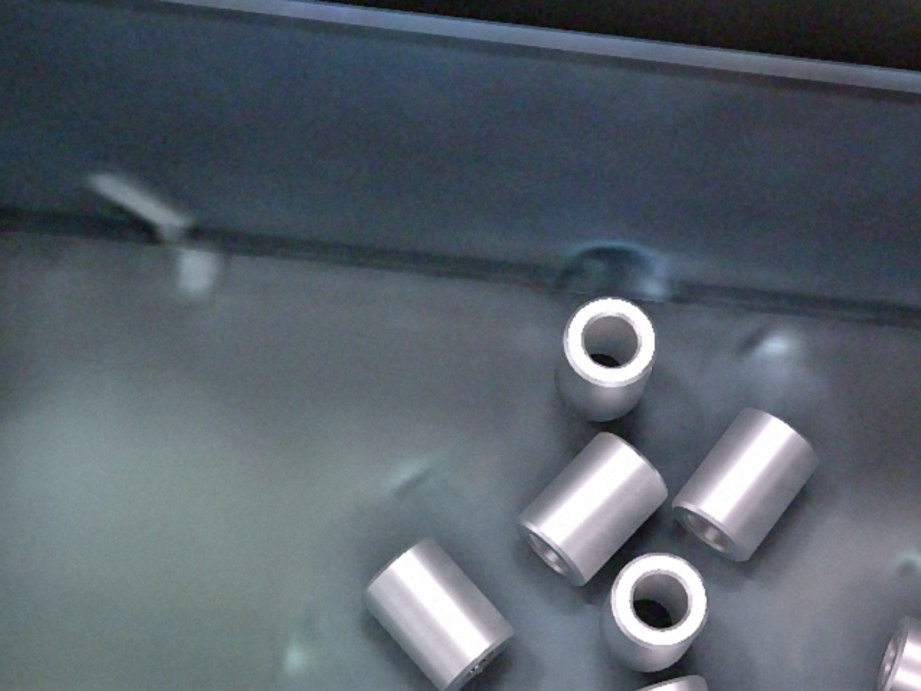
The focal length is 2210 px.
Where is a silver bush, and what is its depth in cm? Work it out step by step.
Position in the image: (423, 615)
Endpoints: (401, 646), (472, 583)
Size in the image = sqrt((472 - 401)^2 + (646 - 583)^2) = 95 px
True size ≈ 1.5 cm
Depth = focal length * true size / size in the image = 2210 * 1.5 / 95 = 34.9 cm
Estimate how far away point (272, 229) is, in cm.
37.2
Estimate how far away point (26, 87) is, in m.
0.34
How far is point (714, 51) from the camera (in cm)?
32.2
